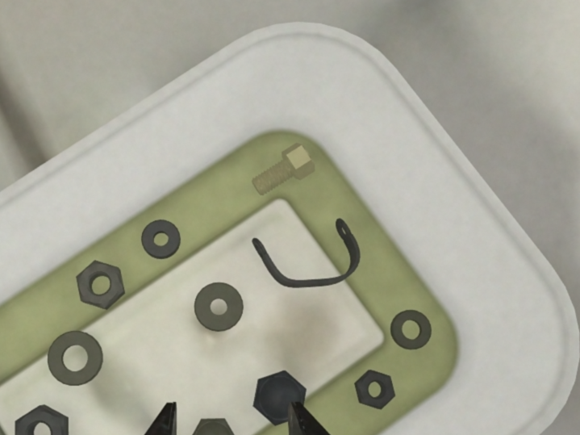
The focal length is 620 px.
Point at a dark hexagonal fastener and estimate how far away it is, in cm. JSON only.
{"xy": [277, 386], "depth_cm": 18.8}
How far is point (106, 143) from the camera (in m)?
0.167
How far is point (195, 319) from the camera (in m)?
0.201
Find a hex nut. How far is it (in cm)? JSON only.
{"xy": [30, 419], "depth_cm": 18.9}
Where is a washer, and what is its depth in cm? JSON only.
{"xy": [233, 310], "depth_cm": 19.9}
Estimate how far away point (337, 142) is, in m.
0.203
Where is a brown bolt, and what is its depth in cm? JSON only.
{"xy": [298, 166], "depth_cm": 20.1}
